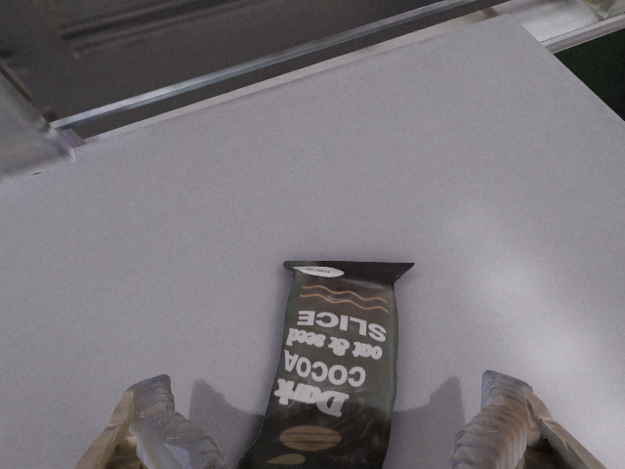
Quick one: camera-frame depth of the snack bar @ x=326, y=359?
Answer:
Roughly 18.9 centimeters
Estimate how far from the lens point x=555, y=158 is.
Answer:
Roughly 26.1 centimeters
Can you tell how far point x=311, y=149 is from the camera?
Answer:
Roughly 26.7 centimeters
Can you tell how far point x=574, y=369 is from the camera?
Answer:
Roughly 19.9 centimeters
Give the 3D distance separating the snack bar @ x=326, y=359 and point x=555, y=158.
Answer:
Roughly 21.7 centimeters
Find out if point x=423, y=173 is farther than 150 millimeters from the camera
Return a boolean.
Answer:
True
